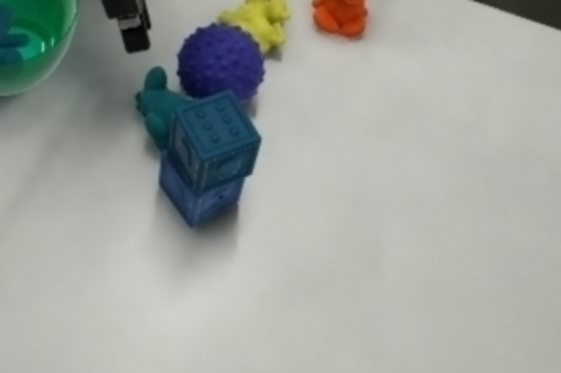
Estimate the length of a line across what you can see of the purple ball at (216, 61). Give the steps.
Actual span: about 8.1 cm
Opposite edges: (178, 57), (263, 66)
Span in the image = sqrt((263 - 178)^2 + (66 - 57)^2) = 85 px
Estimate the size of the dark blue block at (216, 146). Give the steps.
Actual span: about 7.5 cm
Opposite edges: (199, 99), (231, 183)
Span in the image = sqrt((231 - 199)^2 + (183 - 99)^2) = 90 px
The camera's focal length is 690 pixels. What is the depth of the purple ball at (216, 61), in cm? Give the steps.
Depth = focal length * actual span / span in the image = 690 * 8.1 / 85 = 65.8 cm
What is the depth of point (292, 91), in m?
0.707
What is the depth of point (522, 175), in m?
0.669
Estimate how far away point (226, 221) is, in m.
0.606
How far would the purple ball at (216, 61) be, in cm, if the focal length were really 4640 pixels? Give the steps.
Depth = focal length * actual span / span in the image = 4640 * 8.1 / 85 = 442.2 cm
